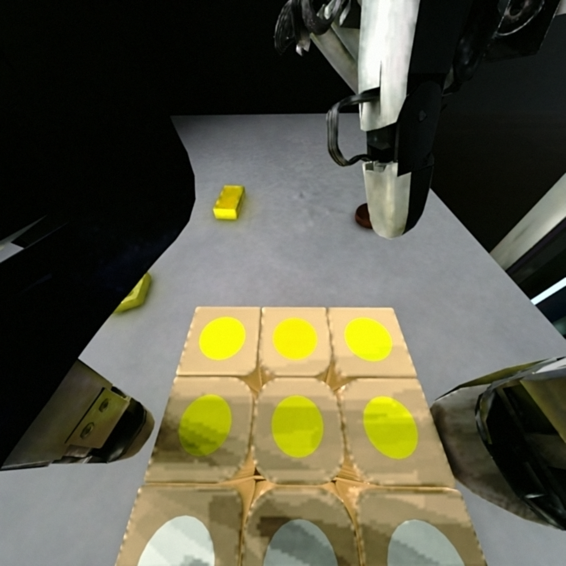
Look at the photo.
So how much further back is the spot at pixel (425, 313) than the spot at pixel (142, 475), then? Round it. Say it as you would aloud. Three inches.
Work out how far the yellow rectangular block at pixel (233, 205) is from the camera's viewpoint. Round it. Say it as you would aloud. Eleven inches.
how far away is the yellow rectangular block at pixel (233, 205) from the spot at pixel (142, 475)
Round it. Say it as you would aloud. Ten inches.
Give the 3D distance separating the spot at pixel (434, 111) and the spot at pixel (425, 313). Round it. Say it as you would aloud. Seven inches.
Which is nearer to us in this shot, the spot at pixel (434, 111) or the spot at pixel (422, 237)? The spot at pixel (434, 111).
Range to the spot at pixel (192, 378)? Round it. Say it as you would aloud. Three inches.
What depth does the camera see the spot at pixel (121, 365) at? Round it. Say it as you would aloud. Seven inches.
